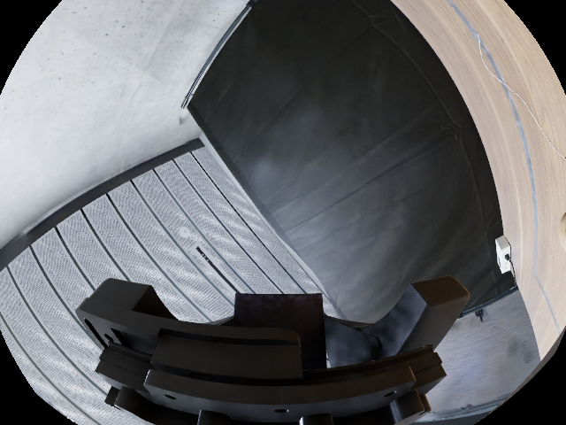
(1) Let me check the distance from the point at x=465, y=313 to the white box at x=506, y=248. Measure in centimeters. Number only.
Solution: 38.9
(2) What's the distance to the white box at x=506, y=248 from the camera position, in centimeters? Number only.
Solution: 44.5
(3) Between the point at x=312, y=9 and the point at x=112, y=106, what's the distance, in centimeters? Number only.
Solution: 85.1
